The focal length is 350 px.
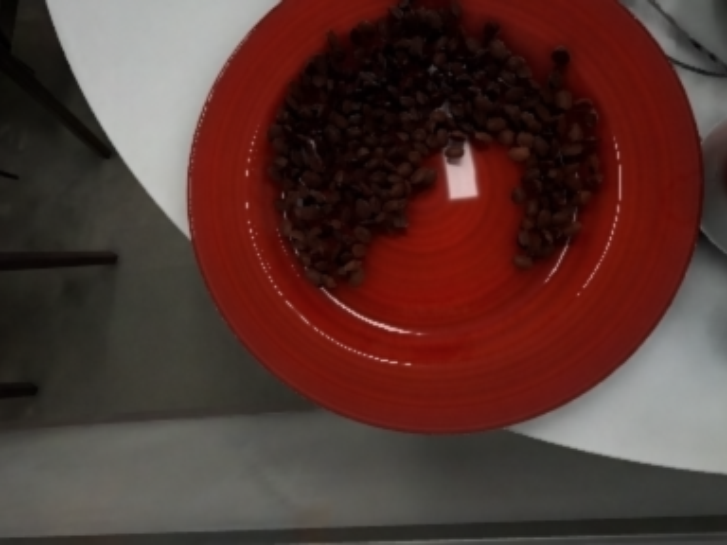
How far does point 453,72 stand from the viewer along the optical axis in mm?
196

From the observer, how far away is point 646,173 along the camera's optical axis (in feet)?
0.599

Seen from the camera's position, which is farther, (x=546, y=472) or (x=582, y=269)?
(x=546, y=472)

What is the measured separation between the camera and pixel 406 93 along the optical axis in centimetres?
20.4

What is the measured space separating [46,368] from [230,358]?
21.59 inches

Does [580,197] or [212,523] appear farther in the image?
[212,523]

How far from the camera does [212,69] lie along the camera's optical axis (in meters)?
0.220

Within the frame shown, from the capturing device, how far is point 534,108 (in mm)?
194

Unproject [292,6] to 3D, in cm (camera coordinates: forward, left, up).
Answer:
(19.5, 4.1, 14.9)

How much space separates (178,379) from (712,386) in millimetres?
1039

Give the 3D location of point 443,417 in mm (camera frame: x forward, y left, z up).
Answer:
(174, -38, -71)

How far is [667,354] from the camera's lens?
19.3cm

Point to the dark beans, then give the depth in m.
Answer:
(442, 137), 0.198 m

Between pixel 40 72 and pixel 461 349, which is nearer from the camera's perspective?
pixel 461 349

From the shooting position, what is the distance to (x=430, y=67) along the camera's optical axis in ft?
0.672

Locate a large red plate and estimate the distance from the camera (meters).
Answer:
(430, 296), 0.199 meters

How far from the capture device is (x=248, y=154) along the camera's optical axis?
0.197 m

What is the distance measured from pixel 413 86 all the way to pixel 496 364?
16.2cm

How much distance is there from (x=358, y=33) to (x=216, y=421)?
837 millimetres
